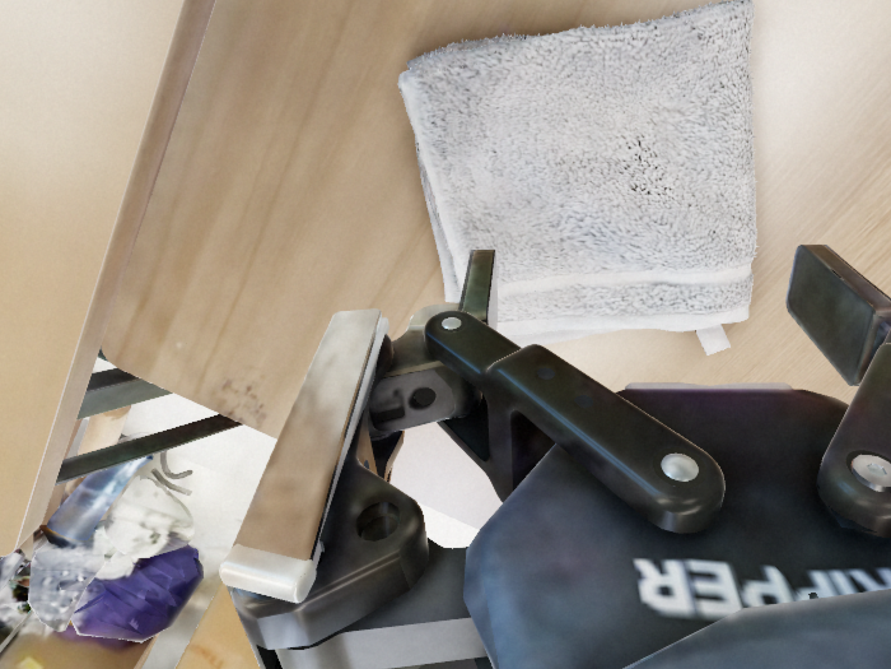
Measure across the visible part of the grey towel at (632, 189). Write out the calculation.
Physical span ≈ 17.1 cm
Edge pixels: (430, 221), (754, 171)
Apparent span = √((754 − 430)² + (221 − 171)²) = 328 px
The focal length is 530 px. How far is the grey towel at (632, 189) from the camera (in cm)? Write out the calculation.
Depth = focal length × physical span ÷ apparent span = 530 × 17.1 ÷ 328 = 27.6 cm
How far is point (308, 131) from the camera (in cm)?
29.1
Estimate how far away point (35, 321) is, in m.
0.20
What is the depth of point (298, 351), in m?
0.36
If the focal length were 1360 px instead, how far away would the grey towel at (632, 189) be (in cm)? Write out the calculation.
Depth = focal length × physical span ÷ apparent span = 1360 × 17.1 ÷ 328 = 70.9 cm
